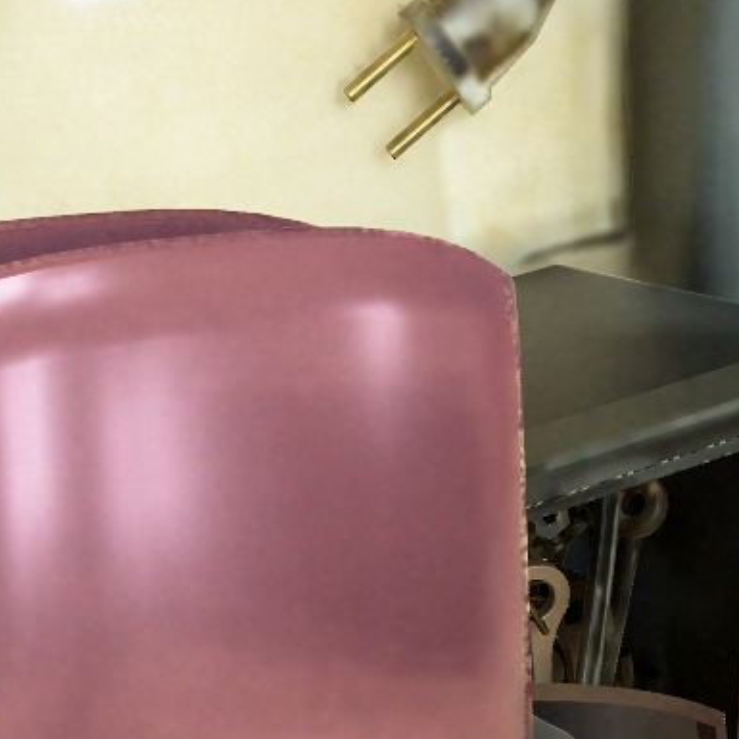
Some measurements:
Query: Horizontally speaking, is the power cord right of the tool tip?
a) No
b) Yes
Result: b) Yes
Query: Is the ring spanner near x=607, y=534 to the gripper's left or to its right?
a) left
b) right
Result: b) right
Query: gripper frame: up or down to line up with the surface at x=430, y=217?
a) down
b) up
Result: a) down
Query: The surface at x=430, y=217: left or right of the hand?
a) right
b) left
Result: a) right
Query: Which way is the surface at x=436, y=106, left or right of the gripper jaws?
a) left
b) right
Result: b) right
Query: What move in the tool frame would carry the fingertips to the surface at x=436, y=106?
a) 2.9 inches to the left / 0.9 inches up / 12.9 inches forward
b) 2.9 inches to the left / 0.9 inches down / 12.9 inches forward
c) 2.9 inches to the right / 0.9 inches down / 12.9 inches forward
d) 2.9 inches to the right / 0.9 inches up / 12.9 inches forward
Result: c) 2.9 inches to the right / 0.9 inches down / 12.9 inches forward
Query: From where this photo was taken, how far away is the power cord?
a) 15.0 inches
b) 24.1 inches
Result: a) 15.0 inches
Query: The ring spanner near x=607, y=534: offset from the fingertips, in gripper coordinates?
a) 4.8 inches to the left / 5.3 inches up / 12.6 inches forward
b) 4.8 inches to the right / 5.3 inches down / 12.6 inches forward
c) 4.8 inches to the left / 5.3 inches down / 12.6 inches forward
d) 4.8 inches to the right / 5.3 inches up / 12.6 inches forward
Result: b) 4.8 inches to the right / 5.3 inches down / 12.6 inches forward
